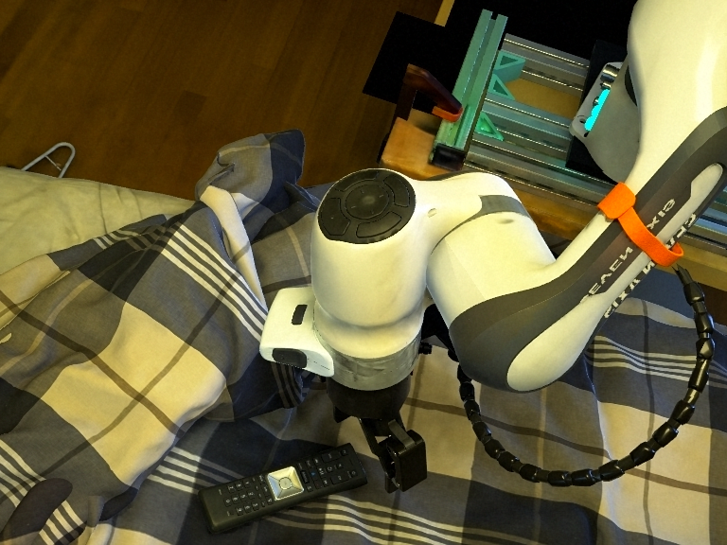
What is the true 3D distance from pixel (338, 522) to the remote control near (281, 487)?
2.9 inches
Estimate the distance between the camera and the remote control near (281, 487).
44.2 inches
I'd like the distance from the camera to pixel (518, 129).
53.1 inches
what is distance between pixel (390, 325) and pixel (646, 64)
10.3 inches
